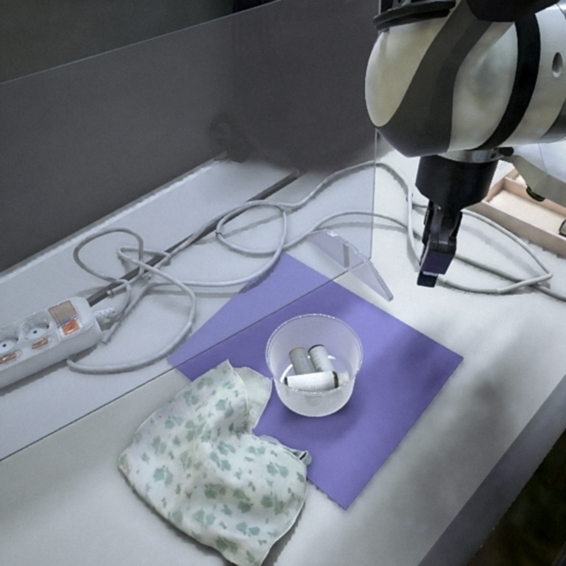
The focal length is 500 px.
Prompt: Quick one: depth of the light grey cable at pixel (x=484, y=266) in mm? Reply in plain English.
Response: That's 761 mm.

Prompt: Checking: how far is pixel (x=378, y=217) from my camera right now in mm? Reply in plain English.
Response: It's about 862 mm away.

Prompt: Please report the distance between the lens and the small bottle at pixel (x=301, y=360). Answer in mm. Reply in plain English.
Response: 640 mm.

Prompt: From this vantage point, how far off is pixel (x=252, y=366) in mm? Reply in plain English.
Response: 666 mm or so.

Prompt: Depth to pixel (x=521, y=116), please. Answer in mm. Reply in plain English.
Response: I'd estimate 318 mm.

Prompt: From this vantage point, how far off is pixel (x=552, y=509) in mm? Reply in plain English.
Response: It's roughly 1203 mm from the lens.

